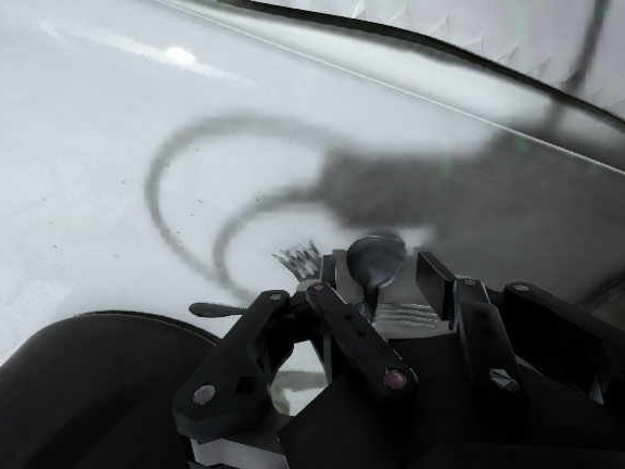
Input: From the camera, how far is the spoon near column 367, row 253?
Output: 18.3 cm.
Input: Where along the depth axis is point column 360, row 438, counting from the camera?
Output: 6.2 cm.
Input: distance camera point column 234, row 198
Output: 16.2 cm.
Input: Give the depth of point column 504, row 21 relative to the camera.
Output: 13.4 cm.
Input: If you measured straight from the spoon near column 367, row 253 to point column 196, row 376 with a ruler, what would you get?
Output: 12.8 cm.
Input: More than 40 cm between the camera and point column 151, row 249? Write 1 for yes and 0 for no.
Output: 0
